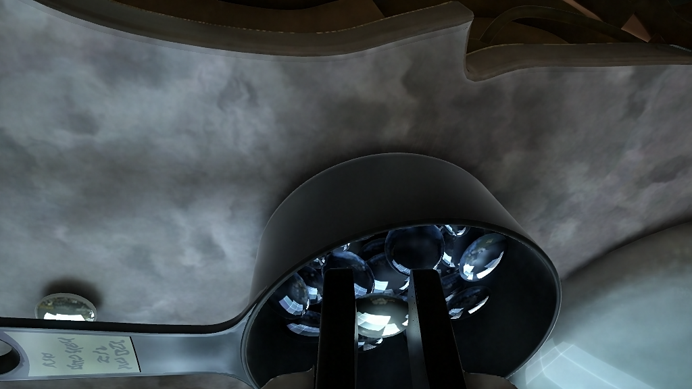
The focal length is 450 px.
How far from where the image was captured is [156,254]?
0.14 m

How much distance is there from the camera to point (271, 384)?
86 millimetres

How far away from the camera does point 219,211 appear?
135mm

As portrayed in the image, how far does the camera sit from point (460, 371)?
3.37 inches

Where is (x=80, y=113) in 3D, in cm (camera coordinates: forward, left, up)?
(11.1, 6.6, 2.0)

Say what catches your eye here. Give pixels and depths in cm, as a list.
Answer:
- small rounded bead [380, 313]: 11.1 cm

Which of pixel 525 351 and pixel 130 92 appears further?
pixel 525 351

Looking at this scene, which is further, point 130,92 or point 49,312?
point 49,312

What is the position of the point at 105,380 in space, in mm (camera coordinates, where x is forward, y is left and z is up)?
(176, 94, -73)

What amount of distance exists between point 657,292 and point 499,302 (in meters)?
0.06

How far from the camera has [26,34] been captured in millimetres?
99

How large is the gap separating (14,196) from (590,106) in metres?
0.16

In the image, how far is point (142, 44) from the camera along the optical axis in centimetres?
10.4

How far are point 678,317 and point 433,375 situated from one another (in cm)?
12.4

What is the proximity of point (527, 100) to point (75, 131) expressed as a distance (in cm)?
12.1

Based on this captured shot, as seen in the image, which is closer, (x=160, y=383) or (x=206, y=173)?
(x=206, y=173)

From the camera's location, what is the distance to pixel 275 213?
0.424 feet

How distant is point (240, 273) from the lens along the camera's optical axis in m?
0.15
